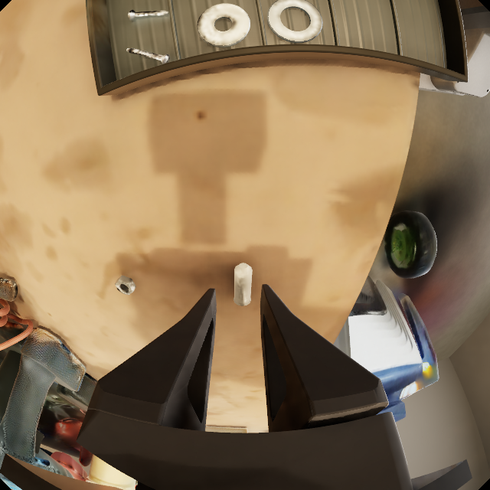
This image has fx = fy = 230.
Operator: Please say distance from gripper finger tip until the small silver cylinder at (x=243, y=298). Report lengths in m.
Robot: 0.01 m
Operator: Measured only along the gripper's pointing direction, how far away from the fingertips is the spot at (x=80, y=364)? Report lengths in m.
Robot: 0.02 m
Operator: Along the gripper's pointing direction, would the spot at (x=216, y=428) lie beyond a 0.07 m advance?
Robot: No
Operator: How far would the fingers have to move in a straight line to touch the nut at (x=123, y=279)? Report lengths in m.
Robot: 0.07 m
